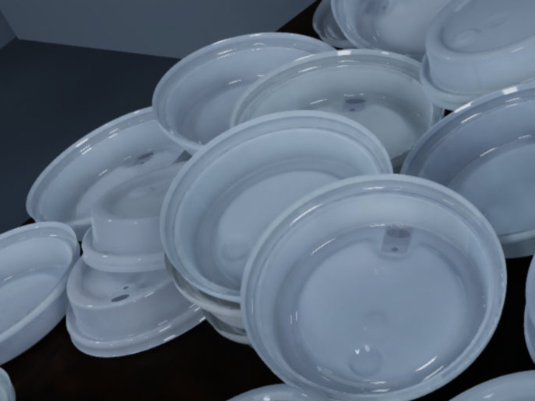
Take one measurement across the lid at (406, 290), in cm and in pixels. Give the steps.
True size ≈ 9.1 cm
Opposite edges: (240, 290), (506, 290)
Size in the image = 506 - 240 = 266 px
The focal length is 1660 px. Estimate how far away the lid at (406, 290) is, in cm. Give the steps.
Depth = focal length · true size / size in the image = 1660 · 9.1 / 266 = 56.8 cm
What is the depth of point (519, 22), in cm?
66.1
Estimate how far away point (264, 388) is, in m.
0.553
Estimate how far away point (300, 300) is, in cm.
58.0
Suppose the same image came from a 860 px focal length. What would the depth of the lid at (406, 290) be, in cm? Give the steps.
Depth = focal length · true size / size in the image = 860 · 9.1 / 266 = 29.4 cm
